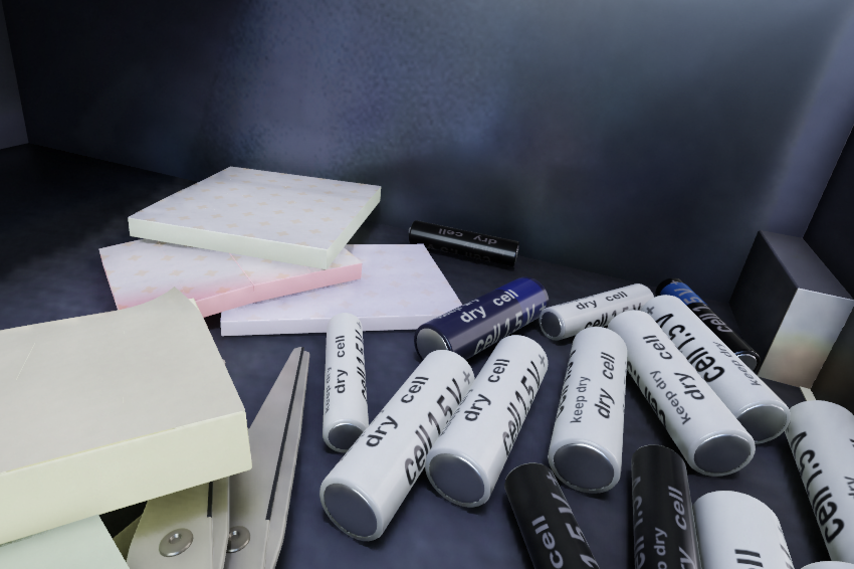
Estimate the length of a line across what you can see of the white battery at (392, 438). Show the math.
Actual size ≈ 1.3 cm
Opposite edges: (370, 424), (425, 459)
Size in the image = √((425 - 370)² + (459 - 424)²) = 65 px
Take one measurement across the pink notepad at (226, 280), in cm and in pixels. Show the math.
Actual size ≈ 7.0 cm
Opposite edges: (106, 274), (326, 285)
Size in the image = √((326 - 106)² + (285 - 274)²) = 220 px
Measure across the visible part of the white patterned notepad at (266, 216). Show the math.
Actual size ≈ 7.8 cm
Opposite edges: (157, 202), (358, 228)
Size in the image = √((358 - 157)² + (228 - 202)²) = 203 px
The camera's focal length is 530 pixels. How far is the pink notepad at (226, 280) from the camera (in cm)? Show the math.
Depth = focal length · actual size / size in the image = 530 · 7.0 / 220 = 16.9 cm
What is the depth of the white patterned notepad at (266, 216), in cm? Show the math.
Depth = focal length · actual size / size in the image = 530 · 7.8 / 203 = 20.4 cm
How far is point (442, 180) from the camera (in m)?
0.23
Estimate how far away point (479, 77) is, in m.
0.20
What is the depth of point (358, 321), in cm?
15.4
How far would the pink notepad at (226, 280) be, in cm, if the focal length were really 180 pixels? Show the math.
Depth = focal length · actual size / size in the image = 180 · 7.0 / 220 = 5.7 cm
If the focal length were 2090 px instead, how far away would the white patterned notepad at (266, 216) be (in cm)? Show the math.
Depth = focal length · actual size / size in the image = 2090 · 7.8 / 203 = 80.3 cm
